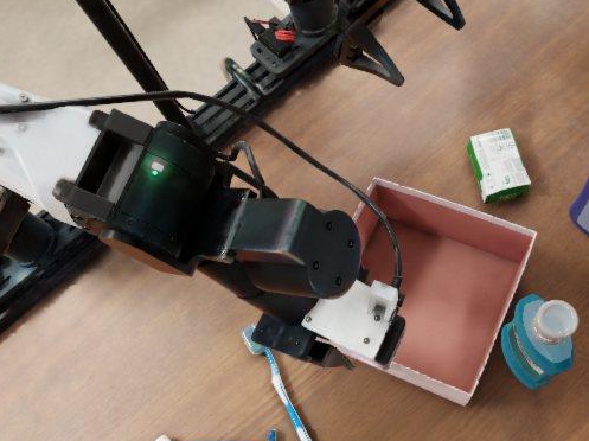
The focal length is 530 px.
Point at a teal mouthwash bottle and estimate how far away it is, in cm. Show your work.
Position in the image: (542, 362)
Opposite edges: (514, 316), (556, 375)
Apparent span = sqrt((556 - 514)^2 + (375 - 316)^2) = 72 px
Physical span: about 6.7 cm
Depth = focal length * physical span / apparent span = 530 * 6.7 / 72 = 49.3 cm
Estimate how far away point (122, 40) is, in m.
0.580
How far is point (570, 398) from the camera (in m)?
0.599
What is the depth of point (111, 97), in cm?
32.4
